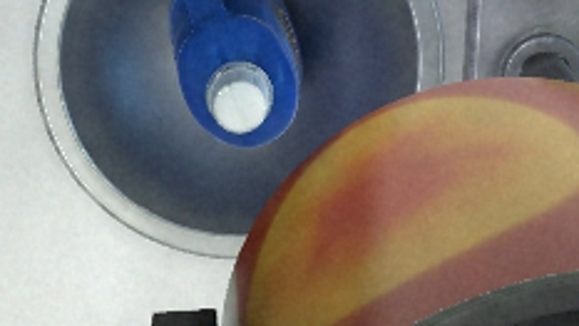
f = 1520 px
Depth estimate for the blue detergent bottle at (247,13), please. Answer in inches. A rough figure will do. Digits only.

23

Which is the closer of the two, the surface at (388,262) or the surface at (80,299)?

surface at (388,262)

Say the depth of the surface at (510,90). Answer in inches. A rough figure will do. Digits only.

6

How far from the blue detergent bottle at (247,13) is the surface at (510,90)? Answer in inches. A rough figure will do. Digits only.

17

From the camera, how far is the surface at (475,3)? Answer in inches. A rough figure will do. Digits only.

24

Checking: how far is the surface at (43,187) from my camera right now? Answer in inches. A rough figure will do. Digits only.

25

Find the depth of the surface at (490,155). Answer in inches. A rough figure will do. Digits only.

6

